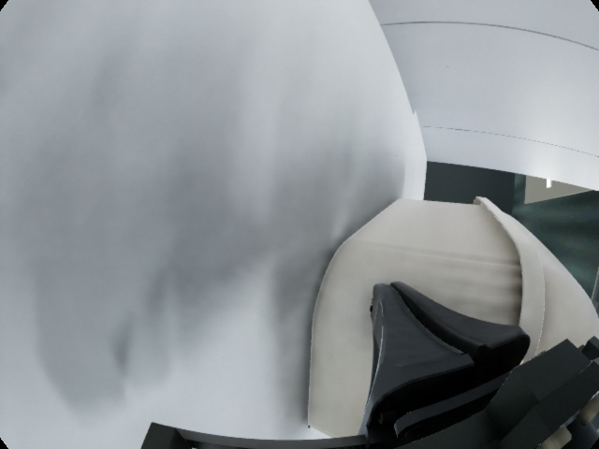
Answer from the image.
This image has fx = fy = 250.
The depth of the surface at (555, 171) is 55 cm.
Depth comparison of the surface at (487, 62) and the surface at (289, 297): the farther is the surface at (487, 62).
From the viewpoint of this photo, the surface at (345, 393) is 15 cm away.
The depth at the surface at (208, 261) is 8 cm.
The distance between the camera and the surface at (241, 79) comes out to 8 cm.
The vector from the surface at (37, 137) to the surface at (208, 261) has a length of 7 cm.
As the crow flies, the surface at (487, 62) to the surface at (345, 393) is 45 cm.
